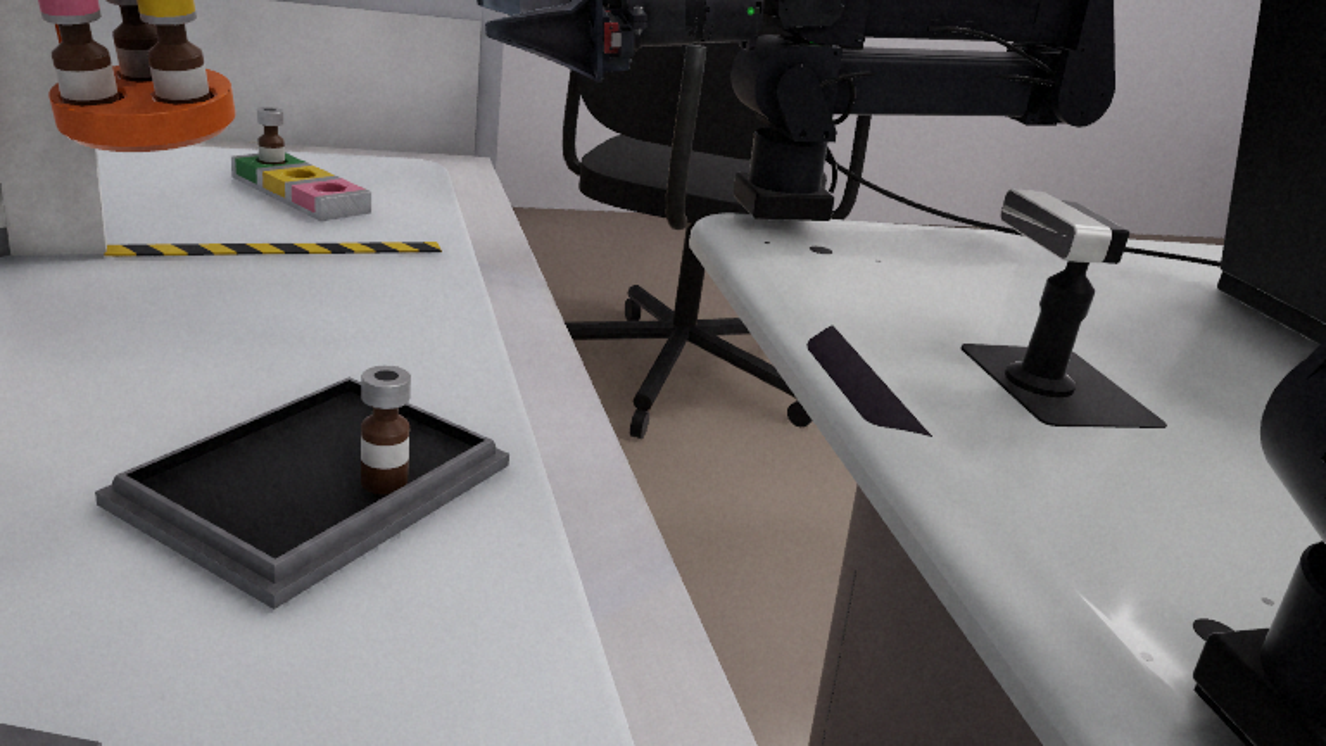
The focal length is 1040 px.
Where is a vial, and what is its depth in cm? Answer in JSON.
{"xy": [271, 140], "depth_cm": 65.9}
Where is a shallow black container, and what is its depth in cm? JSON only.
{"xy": [296, 484], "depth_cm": 35.8}
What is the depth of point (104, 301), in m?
0.49
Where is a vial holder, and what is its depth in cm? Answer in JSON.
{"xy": [334, 195], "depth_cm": 62.2}
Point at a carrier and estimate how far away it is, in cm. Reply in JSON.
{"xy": [175, 130], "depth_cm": 32.6}
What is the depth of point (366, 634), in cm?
30.6
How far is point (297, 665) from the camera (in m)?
0.29
